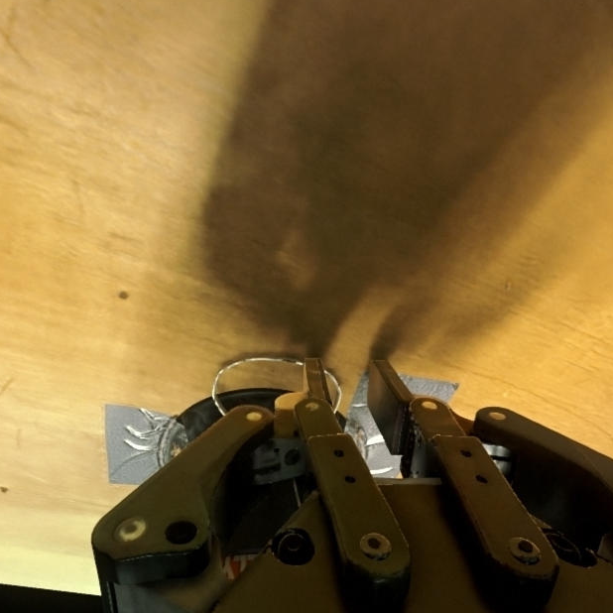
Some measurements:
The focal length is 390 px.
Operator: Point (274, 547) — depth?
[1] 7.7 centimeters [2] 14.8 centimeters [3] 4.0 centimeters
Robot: 1
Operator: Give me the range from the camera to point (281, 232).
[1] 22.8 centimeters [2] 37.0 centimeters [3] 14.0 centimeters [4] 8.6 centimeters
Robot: 3
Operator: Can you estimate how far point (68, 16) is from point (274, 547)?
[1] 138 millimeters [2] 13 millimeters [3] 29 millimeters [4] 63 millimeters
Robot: 1
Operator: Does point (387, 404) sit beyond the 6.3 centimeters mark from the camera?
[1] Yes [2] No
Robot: 1
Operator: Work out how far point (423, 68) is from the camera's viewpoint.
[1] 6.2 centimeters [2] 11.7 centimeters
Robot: 2
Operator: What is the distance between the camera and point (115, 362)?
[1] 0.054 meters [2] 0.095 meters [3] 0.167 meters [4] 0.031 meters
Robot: 3
